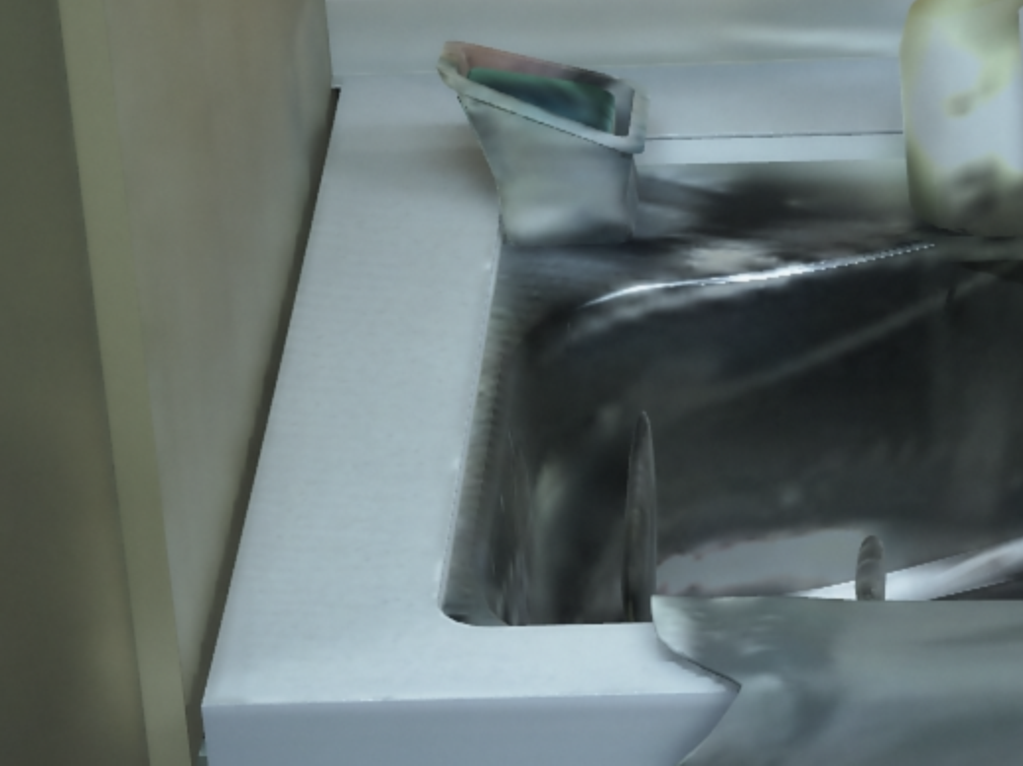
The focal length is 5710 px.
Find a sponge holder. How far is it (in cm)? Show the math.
Location: (596, 201)
Edge pixels: (524, 245), (545, 61)
Size in the image = sqrt((545 - 524)^2 + (245 - 61)^2) = 185 px
Real size ≈ 9.5 cm
Distance from the camera = focal length * real size / size in the image = 5710 * 9.5 / 185 = 293.2 cm
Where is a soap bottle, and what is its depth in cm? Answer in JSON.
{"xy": [970, 71], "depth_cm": 270.2}
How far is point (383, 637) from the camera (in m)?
2.412
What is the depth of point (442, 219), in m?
2.758
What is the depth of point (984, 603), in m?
2.392
